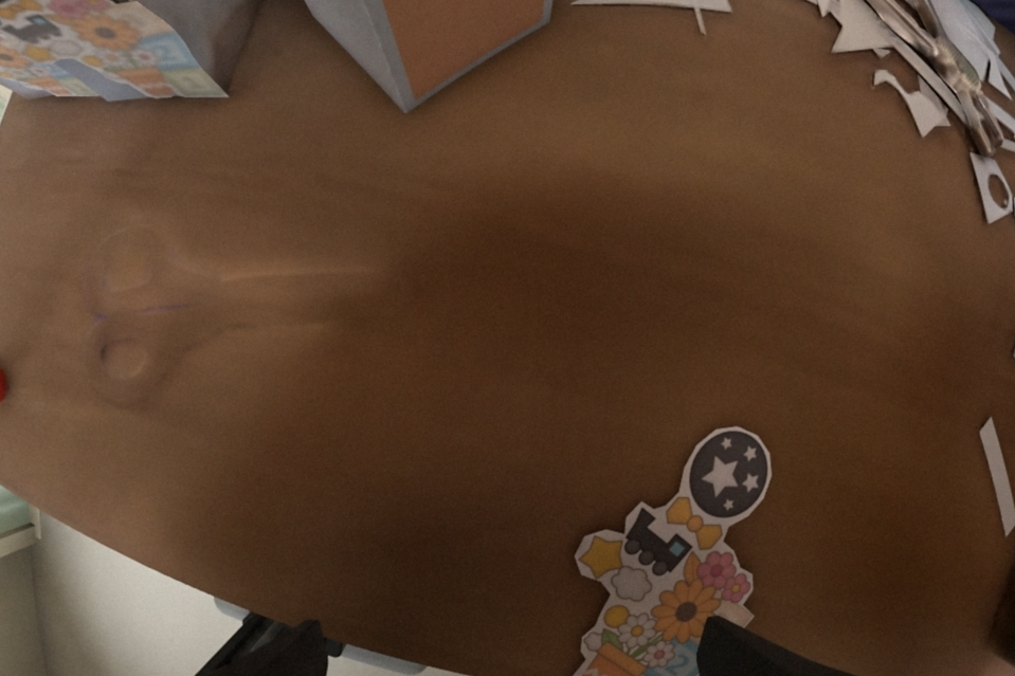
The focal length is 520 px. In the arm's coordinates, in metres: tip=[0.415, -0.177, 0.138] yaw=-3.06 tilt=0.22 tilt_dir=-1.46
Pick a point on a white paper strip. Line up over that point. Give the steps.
White paper strip: pixel (1010, 517)
Where the gripper would land: (510, 562)
Offset right in the picture ≈ 0.243 m
Offset up in the picture ≈ -0.008 m (measured parallel to the ground, though from here the point appears above the landing spot)
Picture right, in the arm's axes = (cos(yaw), sin(yaw)) = (cos(-3.06), sin(-3.06)) = (-0.997, -0.082)
Picture up, in the arm's axes = (-sin(yaw), cos(yaw)) = (0.082, -0.997)
Move = offset right * picture right + offset up * picture up = 0.243 * (-0.997, -0.082) + (-0.008) * (0.082, -0.997) = (-0.243, -0.012) m
Goal = tip + move = (0.415, -0.177) + (-0.243, -0.012) = (0.172, -0.189) m
Distance to move = sqrt((-0.243)^2 + (-0.012)^2) = 0.243 m
Already lined up (within 0.02 m)? 0.243 >= 0.02, so no
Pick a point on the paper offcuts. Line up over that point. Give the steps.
Paper offcuts: pixel (862, 33)
Where the gripper would land: (510, 562)
Offset right in the picture ≈ 0.152 m
Offset up in the picture ≈ 0.206 m
Picture right, in the arm's axes = (cos(yaw), sin(yaw)) = (cos(-3.06), sin(-3.06)) = (-0.997, -0.082)
Picture up, in the arm's axes = (-sin(yaw), cos(yaw)) = (0.082, -0.997)
Move = offset right * picture right + offset up * picture up = 0.152 * (-0.997, -0.082) + 0.206 * (0.082, -0.997) = (-0.135, -0.218) m
Goal = tip + move = (0.415, -0.177) + (-0.135, -0.218) = (0.280, -0.395) m
Distance to move = sqrt((-0.135)^2 + (-0.218)^2) = 0.256 m
Already lined up (within 0.02 m)? 0.256 >= 0.02, so no
